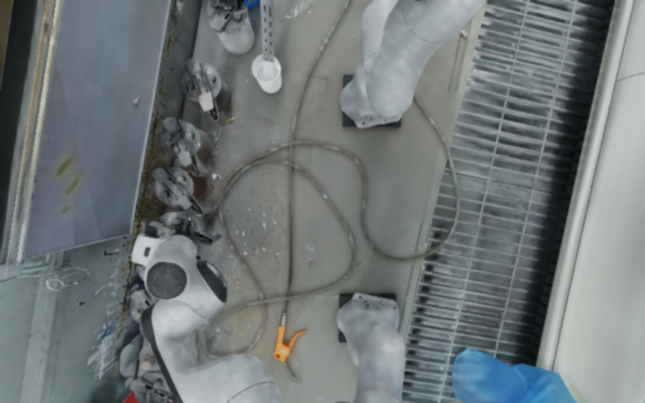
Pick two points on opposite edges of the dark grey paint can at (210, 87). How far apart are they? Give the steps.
Real size ~ 10.1 cm
Endpoints: (197, 102), (220, 77)
Size in the image = sqrt((220 - 197)**2 + (102 - 77)**2) = 34 px
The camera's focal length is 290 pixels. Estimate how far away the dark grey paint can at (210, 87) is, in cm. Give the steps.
Depth = focal length * real size / size in the image = 290 * 10.1 / 34 = 86.1 cm
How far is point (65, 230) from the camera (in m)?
0.51
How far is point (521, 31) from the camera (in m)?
1.06
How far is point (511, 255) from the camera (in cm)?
110.3
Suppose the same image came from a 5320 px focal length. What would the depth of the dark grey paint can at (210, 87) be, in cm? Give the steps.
Depth = focal length * real size / size in the image = 5320 * 10.1 / 34 = 1580.4 cm
